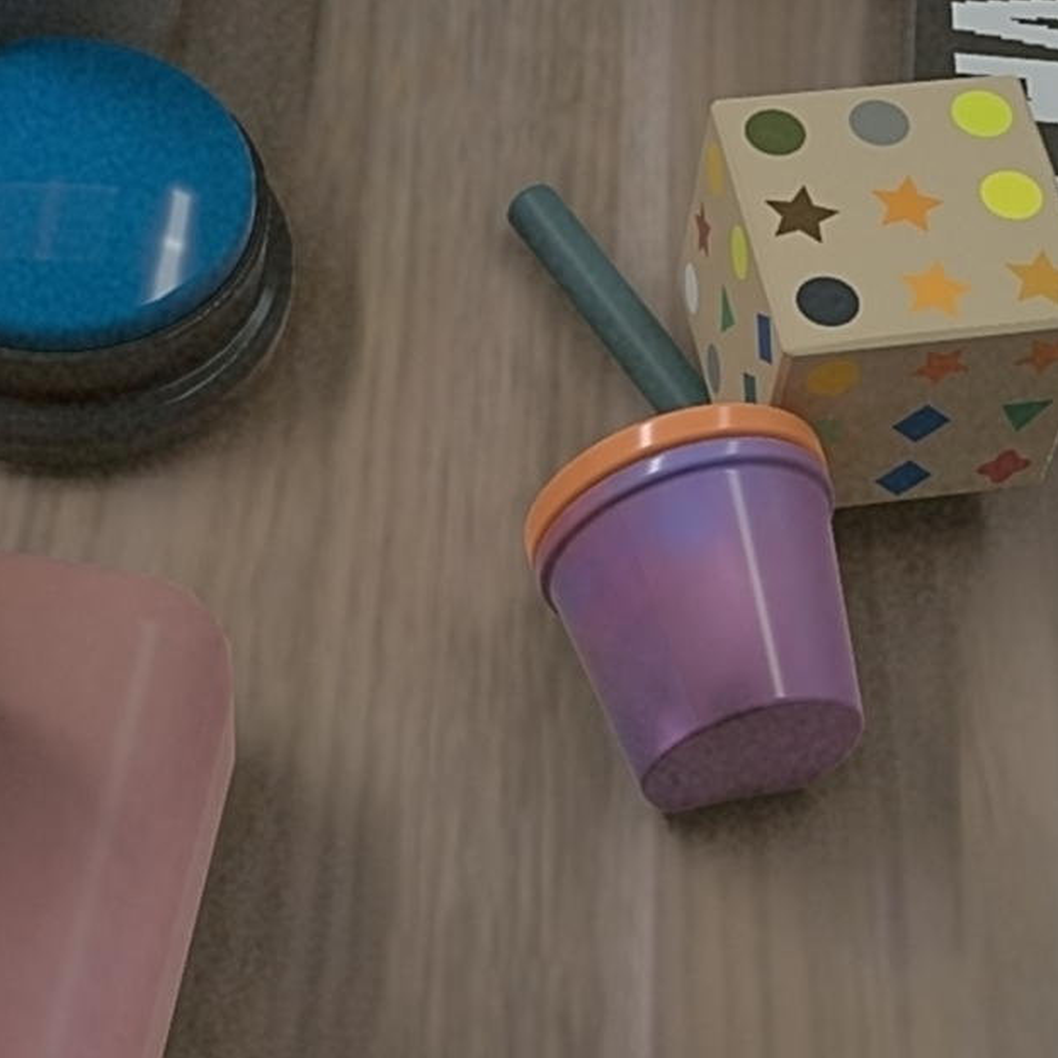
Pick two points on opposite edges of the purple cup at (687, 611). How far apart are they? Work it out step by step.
Physical span ≈ 5.1 cm
Endpoints: (571, 641), (838, 574)
Span in pixels = √((838 - 571)² + (641 - 574)²) = 275 px
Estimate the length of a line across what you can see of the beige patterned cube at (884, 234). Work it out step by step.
Physical span ≈ 7.9 cm
Endpoints: (868, 86), (914, 498)
Span in pixels = √((914 - 868)² + (498 - 86)²) = 415 px
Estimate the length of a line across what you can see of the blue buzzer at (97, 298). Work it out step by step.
Physical span ≈ 8.8 cm
Endpoints: (14, 40), (148, 454)
Span in pixels = √((148 - 14)² + (454 - 40)²) = 435 px
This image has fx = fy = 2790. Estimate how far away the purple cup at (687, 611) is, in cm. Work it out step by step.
Depth = focal length × physical span / span in pixels = 2790 × 5.1 / 275 = 51.7 cm
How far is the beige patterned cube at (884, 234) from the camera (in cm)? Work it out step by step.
Depth = focal length × physical span / span in pixels = 2790 × 7.9 / 415 = 53.1 cm
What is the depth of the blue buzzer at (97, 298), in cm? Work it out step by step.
Depth = focal length × physical span / span in pixels = 2790 × 8.8 / 435 = 56.4 cm
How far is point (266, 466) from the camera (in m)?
0.561
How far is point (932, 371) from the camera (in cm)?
51.4
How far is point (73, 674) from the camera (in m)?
0.467
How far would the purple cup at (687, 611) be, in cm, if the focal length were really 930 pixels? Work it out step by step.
Depth = focal length × physical span / span in pixels = 930 × 5.1 / 275 = 17.2 cm
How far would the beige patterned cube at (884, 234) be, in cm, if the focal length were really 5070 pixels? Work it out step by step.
Depth = focal length × physical span / span in pixels = 5070 × 7.9 / 415 = 96.5 cm
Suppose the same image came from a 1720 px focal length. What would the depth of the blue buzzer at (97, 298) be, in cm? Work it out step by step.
Depth = focal length × physical span / span in pixels = 1720 × 8.8 / 435 = 34.8 cm
